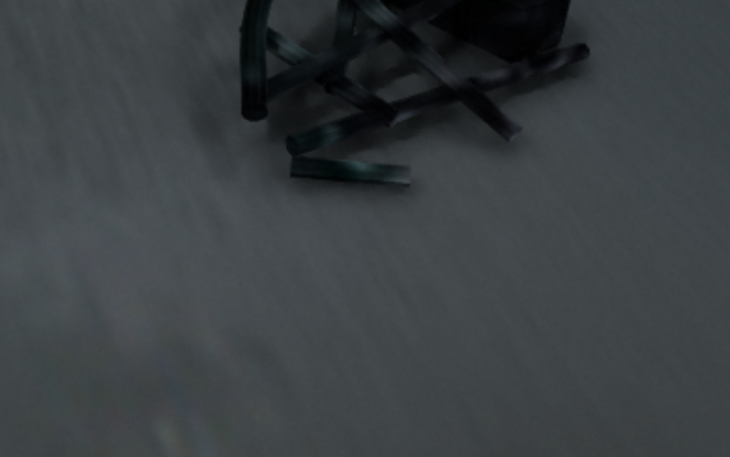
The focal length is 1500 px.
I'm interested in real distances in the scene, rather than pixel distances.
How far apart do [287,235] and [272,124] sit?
30 millimetres

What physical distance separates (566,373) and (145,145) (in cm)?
7.8

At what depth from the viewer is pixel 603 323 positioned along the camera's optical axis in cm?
22.4

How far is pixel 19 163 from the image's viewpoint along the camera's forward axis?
0.766 feet

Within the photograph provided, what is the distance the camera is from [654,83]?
0.282 meters

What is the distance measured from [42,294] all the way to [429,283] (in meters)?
0.057

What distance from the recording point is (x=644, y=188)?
0.833 ft

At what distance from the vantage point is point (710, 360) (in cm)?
22.1

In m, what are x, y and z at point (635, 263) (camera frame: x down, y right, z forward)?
(0.005, 0.043, 0.237)

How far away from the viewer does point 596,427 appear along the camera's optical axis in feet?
0.675

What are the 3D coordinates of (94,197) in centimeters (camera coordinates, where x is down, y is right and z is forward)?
(-0.5, -4.1, 22.9)

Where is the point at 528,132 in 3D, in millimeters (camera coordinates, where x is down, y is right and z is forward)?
(-17, 29, 262)

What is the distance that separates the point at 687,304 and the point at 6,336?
101 millimetres

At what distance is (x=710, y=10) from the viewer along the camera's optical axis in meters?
0.310

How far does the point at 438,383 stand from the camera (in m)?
0.208

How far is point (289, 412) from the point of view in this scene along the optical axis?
7.85 inches
